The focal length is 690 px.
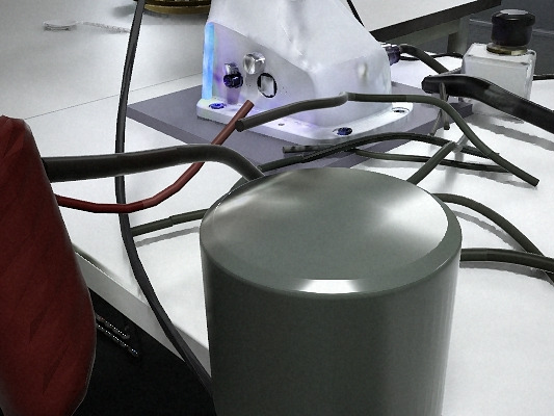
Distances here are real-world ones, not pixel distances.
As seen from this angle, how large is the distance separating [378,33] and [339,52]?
1.897ft

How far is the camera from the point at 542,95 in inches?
29.61

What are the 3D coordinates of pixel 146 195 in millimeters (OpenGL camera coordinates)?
(-104, 10, -550)

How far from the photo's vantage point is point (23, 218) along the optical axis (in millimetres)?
208

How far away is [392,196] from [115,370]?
1.303m

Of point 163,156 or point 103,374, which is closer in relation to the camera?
point 163,156

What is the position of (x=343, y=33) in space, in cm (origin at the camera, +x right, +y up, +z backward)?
(6.0, 15.7, -62.0)

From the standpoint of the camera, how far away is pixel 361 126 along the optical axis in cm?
61.5

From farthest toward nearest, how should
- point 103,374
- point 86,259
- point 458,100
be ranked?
point 103,374, point 458,100, point 86,259

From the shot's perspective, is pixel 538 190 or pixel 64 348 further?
pixel 538 190

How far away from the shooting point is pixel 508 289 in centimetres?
42.2

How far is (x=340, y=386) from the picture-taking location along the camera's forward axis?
26.6 cm

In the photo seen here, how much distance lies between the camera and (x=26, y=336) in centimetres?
21.0

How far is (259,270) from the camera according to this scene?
0.845 ft

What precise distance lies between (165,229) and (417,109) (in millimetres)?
305

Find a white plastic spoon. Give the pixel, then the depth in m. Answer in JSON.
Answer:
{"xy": [52, 23], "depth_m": 1.173}

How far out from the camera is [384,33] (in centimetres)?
116.4

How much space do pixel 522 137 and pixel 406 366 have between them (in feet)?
1.417
